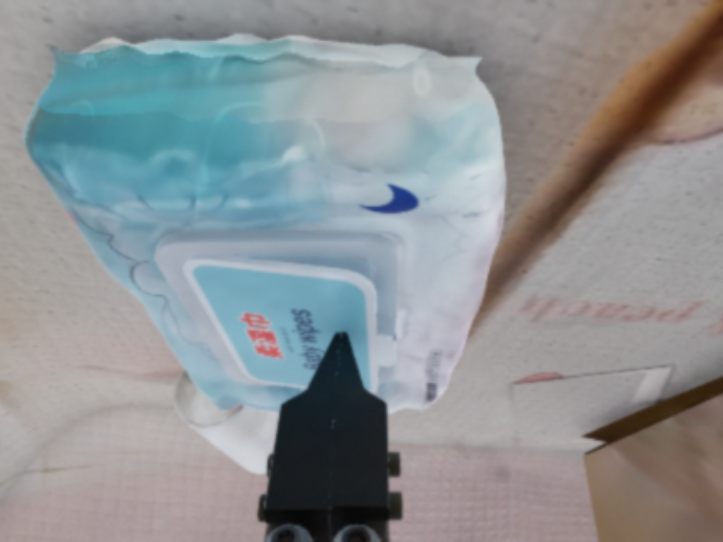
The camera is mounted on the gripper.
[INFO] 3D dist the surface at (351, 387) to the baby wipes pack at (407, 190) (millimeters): 49
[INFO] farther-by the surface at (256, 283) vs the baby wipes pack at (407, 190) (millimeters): 23
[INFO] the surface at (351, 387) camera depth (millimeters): 124
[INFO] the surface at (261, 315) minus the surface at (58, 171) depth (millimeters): 40
